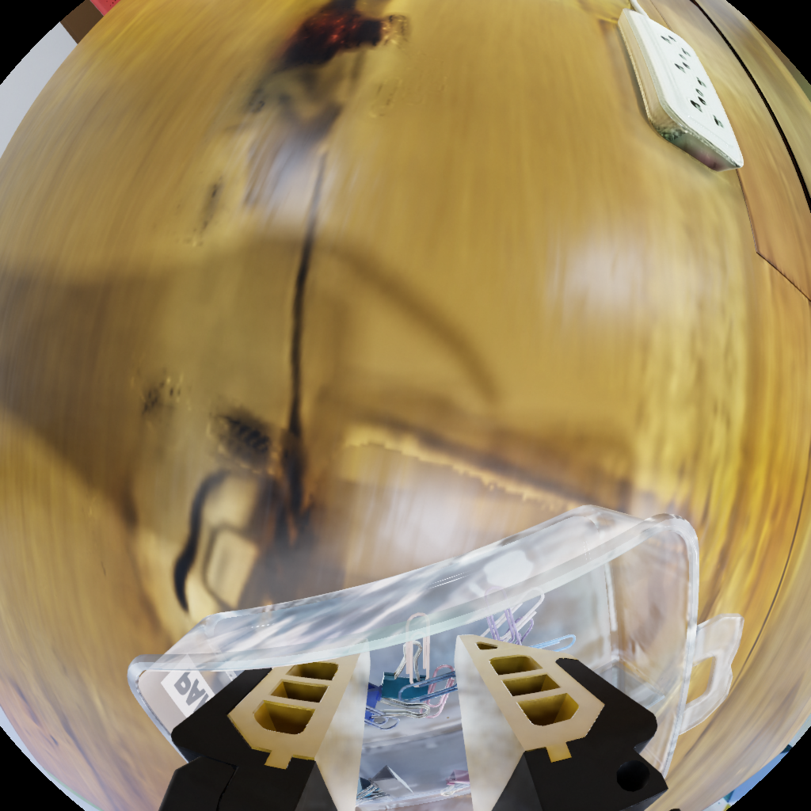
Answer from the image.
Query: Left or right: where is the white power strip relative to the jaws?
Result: right
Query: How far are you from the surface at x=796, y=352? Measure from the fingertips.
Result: 24.1cm
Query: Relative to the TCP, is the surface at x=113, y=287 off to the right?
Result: no
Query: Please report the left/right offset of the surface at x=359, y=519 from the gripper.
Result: left 1.6cm
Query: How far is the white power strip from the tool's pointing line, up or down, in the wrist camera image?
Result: up 20.4cm
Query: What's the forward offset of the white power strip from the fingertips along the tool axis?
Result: 1.9cm
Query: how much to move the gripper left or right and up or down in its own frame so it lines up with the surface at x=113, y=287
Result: left 10.9cm, up 12.0cm
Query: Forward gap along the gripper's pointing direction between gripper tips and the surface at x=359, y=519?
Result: 0.9cm
